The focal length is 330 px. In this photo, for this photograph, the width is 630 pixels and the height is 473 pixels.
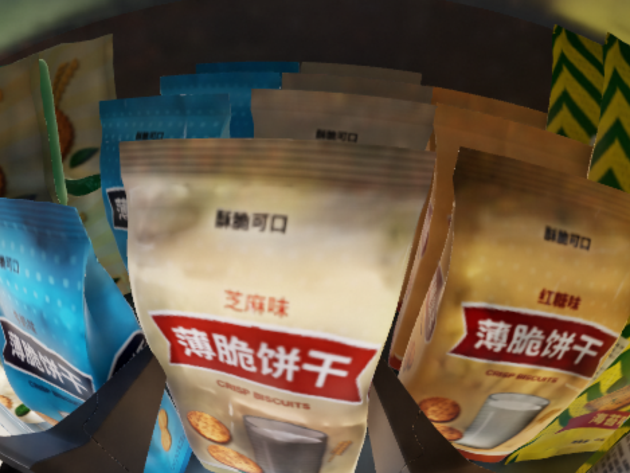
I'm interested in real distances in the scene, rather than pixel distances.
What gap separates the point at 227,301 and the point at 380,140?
107 millimetres

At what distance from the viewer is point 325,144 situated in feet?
0.264

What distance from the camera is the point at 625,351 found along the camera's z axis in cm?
8.6

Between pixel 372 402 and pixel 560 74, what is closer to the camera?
pixel 372 402

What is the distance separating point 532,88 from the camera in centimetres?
26.2

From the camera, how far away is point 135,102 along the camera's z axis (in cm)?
15.3

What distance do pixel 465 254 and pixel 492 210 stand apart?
0.059 feet

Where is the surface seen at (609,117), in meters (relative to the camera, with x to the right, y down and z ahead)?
(0.140, -0.056, 0.105)

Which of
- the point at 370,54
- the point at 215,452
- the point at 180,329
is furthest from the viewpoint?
the point at 370,54

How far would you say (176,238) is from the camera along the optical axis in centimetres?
8.7

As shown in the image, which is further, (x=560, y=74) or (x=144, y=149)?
(x=560, y=74)

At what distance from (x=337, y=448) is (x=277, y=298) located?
71 mm

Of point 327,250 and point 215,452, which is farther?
point 215,452

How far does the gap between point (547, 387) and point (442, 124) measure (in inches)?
5.13

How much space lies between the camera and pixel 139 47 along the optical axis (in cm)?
31.9

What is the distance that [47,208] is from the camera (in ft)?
0.225

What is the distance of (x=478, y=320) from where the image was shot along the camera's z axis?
108 mm

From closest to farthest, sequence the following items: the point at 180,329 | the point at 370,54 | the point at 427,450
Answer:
the point at 427,450
the point at 180,329
the point at 370,54

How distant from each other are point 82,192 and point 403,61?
0.996 ft

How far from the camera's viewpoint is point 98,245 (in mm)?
212

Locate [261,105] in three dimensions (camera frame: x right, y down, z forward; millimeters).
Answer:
(-28, -68, 160)

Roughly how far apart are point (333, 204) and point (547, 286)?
8.2cm

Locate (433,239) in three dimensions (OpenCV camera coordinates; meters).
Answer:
(0.058, 0.002, 0.154)
